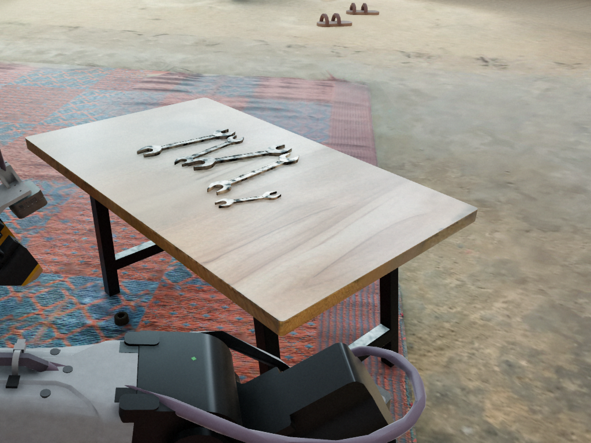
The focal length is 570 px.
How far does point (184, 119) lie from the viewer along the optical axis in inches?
41.89

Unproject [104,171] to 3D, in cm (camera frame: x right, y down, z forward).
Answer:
(-28.6, -7.6, 85.1)

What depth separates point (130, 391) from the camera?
313 mm

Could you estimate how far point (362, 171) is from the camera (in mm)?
885

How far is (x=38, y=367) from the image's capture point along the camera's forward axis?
0.310 meters

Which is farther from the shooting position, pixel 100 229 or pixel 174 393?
pixel 100 229

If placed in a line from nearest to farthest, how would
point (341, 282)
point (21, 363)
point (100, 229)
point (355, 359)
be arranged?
point (21, 363) → point (355, 359) → point (341, 282) → point (100, 229)

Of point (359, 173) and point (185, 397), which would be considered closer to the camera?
point (185, 397)

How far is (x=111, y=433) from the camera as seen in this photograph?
1.002ft

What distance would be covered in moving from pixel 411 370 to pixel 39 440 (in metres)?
0.229

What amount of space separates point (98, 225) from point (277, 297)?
502 mm

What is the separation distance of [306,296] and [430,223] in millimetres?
235

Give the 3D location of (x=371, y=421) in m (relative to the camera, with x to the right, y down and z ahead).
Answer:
(0.048, 0.126, 0.356)

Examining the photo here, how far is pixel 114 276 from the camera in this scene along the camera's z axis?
1037 millimetres

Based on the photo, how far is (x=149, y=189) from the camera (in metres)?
0.803

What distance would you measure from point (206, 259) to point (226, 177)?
0.732 ft

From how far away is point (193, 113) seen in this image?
1091 millimetres

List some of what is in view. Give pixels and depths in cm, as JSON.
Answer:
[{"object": "long silver wrench", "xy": [272, 149], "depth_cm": 93.4}, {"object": "small silver wrench", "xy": [225, 201], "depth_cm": 77.3}]
